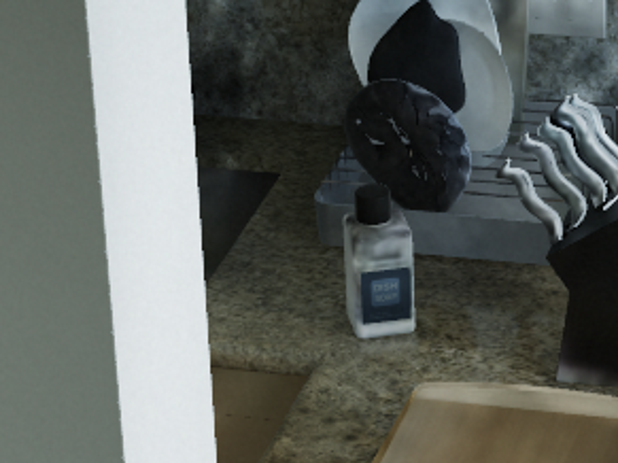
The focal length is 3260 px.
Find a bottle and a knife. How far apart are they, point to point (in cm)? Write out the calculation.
Bottle: pixel (383, 249), depth ≈ 374.1 cm
Knife: pixel (563, 139), depth ≈ 357.8 cm
Offset in the image plane ≈ 21.7 cm
Depth offset = 374.1 - 357.8 = 16.3 cm
Distance = √(offset in the image plane² + depth offset²) = √(21.7² + 16.3²) = 27.1 cm
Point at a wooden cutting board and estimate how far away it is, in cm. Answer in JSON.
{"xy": [461, 455], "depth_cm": 348.7}
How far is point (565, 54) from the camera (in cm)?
415.7
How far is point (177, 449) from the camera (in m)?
1.686
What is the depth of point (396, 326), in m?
3.792
